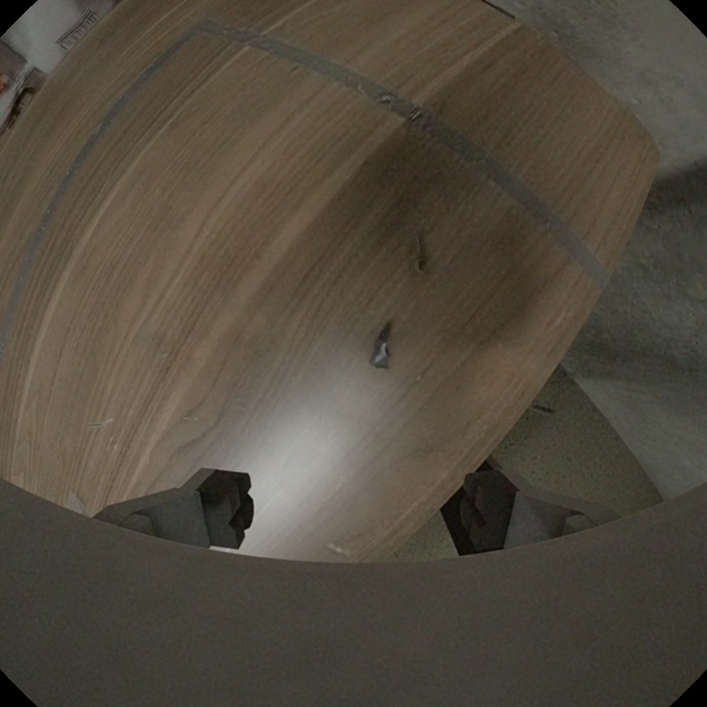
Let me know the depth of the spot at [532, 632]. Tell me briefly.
I'd say 2.2 cm.
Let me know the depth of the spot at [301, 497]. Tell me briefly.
I'd say 23.5 cm.
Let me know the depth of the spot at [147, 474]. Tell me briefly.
I'd say 23.7 cm.
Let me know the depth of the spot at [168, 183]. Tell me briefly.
I'd say 21.4 cm.
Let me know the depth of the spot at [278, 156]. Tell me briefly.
I'd say 21.2 cm.
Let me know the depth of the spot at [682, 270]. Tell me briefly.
I'd say 31.0 cm.
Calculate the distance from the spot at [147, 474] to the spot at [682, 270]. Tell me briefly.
Roughly 73.6 cm.
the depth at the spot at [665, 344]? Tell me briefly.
The camera is 46.9 cm from the spot at [665, 344].
